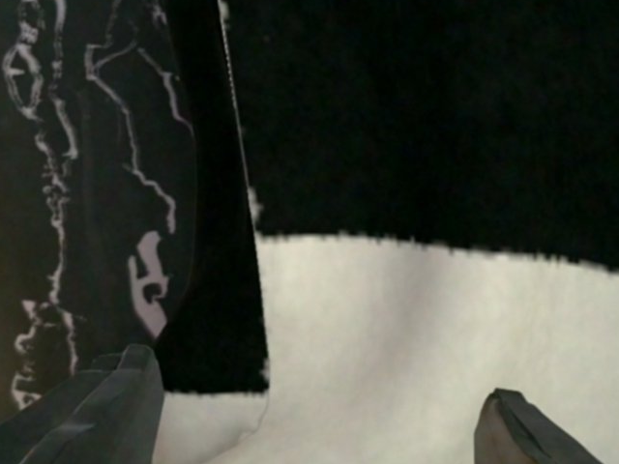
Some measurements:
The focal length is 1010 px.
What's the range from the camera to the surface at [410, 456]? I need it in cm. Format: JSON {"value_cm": 20.7}
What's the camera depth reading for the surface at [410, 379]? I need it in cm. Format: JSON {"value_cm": 20.7}
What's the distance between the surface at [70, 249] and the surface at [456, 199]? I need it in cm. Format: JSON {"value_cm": 18.5}
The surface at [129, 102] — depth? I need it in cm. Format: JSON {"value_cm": 35.7}
